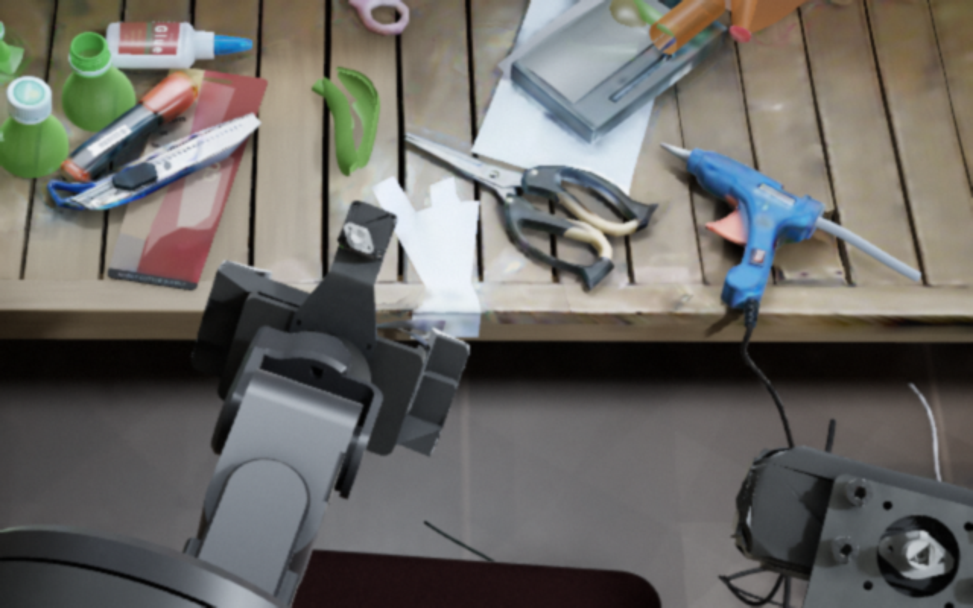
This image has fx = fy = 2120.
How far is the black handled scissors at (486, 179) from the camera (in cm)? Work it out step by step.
Physical span ≈ 16.4 cm
Edge pixels: (404, 140), (606, 238)
Span in the image = sqrt((606 - 404)^2 + (238 - 140)^2) = 225 px
Distance = focal length * physical span / span in the image = 2120 * 16.4 / 225 = 154.5 cm
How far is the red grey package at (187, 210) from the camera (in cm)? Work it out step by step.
Physical span ≈ 5.5 cm
Edge pixels: (147, 196), (220, 221)
Span in the image = sqrt((220 - 147)^2 + (221 - 196)^2) = 77 px
Distance = focal length * physical span / span in the image = 2120 * 5.5 / 77 = 151.4 cm
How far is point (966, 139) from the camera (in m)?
1.56
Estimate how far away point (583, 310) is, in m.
1.44
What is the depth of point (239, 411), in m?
1.05
